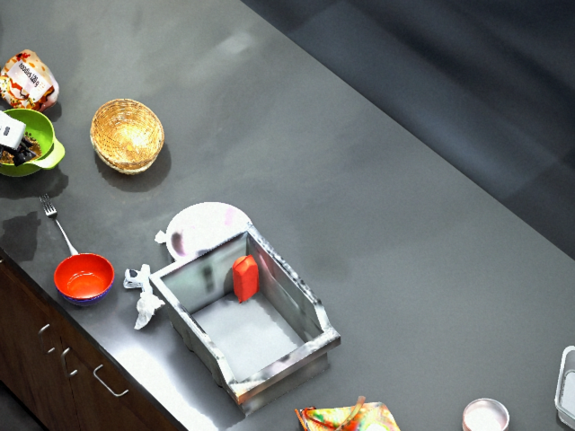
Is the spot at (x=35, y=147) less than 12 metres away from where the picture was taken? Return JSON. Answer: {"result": true}
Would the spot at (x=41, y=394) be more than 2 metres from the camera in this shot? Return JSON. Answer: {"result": true}
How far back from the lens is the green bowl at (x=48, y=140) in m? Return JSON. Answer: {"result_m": 4.73}
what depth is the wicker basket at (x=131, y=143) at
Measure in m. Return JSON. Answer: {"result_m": 4.74}
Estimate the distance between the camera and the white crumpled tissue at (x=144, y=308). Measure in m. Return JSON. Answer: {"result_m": 4.38}
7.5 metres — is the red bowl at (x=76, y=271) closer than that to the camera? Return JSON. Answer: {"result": true}
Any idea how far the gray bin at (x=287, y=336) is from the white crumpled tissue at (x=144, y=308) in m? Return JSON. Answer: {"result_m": 0.33}
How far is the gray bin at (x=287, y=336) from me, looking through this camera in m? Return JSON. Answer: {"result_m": 4.35}
